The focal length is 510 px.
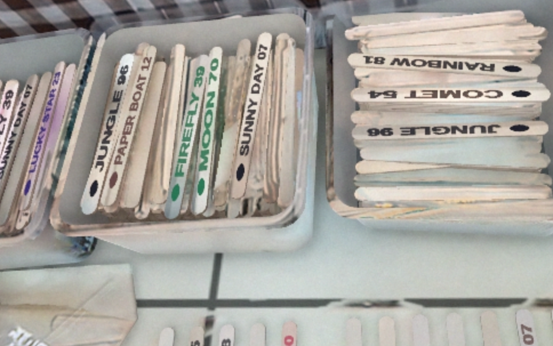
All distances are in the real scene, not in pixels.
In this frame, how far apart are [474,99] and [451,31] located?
0.056 metres

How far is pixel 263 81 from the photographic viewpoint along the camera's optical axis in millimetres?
345

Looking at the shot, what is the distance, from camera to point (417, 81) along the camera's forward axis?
0.329 metres

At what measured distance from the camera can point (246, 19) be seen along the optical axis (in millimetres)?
357

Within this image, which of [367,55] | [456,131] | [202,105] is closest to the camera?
[456,131]

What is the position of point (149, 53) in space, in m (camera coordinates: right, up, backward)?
(-0.090, 0.086, -0.381)

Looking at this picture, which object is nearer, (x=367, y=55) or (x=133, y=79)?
(x=367, y=55)

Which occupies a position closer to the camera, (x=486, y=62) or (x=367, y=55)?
(x=486, y=62)

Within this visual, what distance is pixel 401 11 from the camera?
0.356m

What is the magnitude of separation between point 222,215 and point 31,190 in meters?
0.138

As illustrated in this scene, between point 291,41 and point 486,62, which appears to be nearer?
point 486,62

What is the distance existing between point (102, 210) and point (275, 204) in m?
0.114

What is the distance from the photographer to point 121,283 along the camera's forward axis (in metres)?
0.370

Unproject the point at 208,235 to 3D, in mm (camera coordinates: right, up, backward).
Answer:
(-41, -38, -319)

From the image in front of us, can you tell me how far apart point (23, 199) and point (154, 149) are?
0.319 feet

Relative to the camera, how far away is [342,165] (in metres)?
0.331

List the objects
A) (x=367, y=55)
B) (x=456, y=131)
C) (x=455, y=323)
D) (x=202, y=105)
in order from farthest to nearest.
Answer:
(x=202, y=105), (x=367, y=55), (x=456, y=131), (x=455, y=323)

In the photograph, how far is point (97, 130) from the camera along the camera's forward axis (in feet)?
1.203

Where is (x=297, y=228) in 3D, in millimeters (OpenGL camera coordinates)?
(13, -34, -309)

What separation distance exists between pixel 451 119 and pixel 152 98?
8.07 inches

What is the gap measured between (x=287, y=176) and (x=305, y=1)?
0.129 metres

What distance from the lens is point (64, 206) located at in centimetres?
33.1

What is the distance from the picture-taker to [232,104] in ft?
1.152
